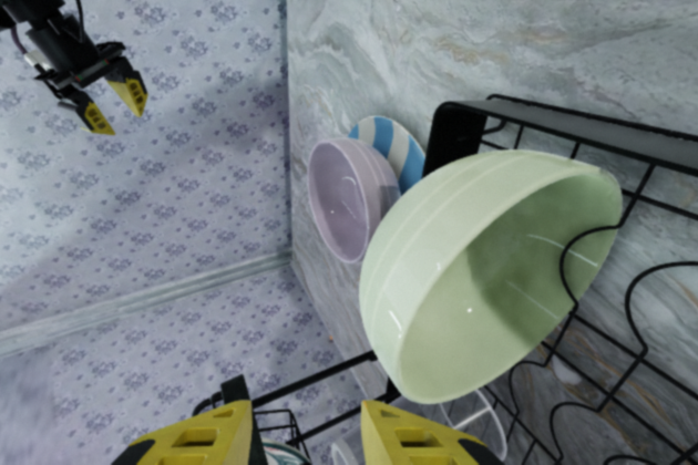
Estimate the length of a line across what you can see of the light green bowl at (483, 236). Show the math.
True size ≈ 12.5 cm
Opposite edges: (379, 360), (578, 161)
Size in pixels = sqrt((578 - 379)^2 + (360 - 161)^2) = 281 px
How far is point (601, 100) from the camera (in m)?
0.20
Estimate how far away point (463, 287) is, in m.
0.25
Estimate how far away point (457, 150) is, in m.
0.25
